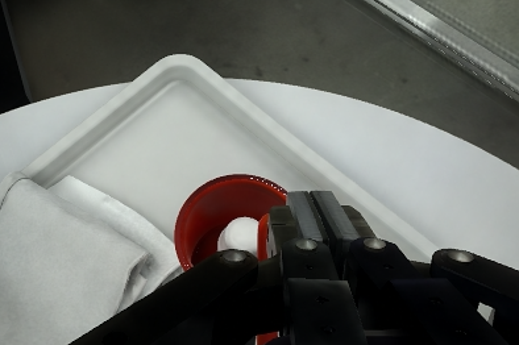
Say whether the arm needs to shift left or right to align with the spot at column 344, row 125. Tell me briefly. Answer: The spot at column 344, row 125? right.
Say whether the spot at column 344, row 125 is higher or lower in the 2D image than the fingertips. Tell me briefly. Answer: The spot at column 344, row 125 is higher in the 2D image.
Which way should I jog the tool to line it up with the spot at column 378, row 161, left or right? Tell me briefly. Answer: The spot at column 378, row 161? right.
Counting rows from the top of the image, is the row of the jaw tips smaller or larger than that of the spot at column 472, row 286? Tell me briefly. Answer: The row number is smaller for the jaw tips.
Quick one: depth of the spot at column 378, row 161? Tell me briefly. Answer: Roughly 460 mm from the viewpoint.
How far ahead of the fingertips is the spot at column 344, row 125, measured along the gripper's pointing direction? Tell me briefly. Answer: 317 mm.
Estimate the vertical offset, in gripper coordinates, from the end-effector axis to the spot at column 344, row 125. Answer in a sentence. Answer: It's 50 mm down in the gripper's frame.
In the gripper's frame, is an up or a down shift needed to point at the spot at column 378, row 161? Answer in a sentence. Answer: Move down.
